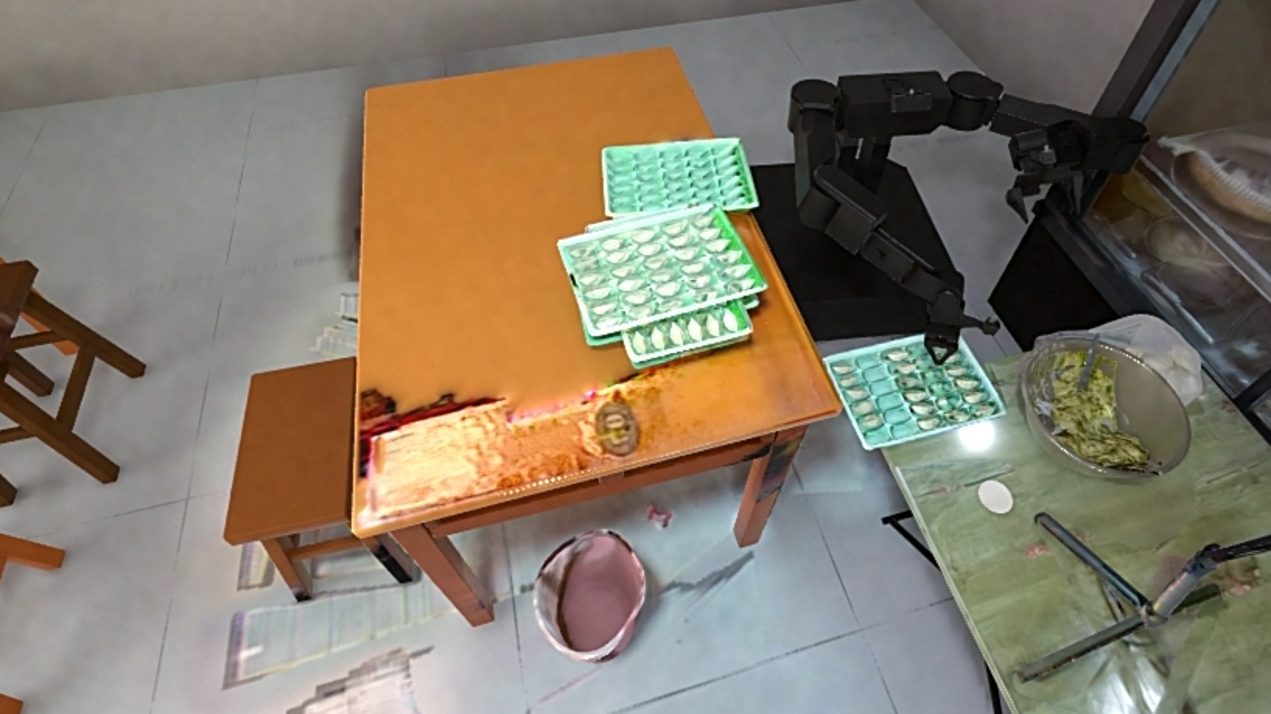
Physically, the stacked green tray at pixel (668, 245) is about 0.33 meters in length.
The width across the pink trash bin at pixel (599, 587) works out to 0.24 meters.
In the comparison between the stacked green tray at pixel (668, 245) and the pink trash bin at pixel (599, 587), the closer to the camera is the stacked green tray.
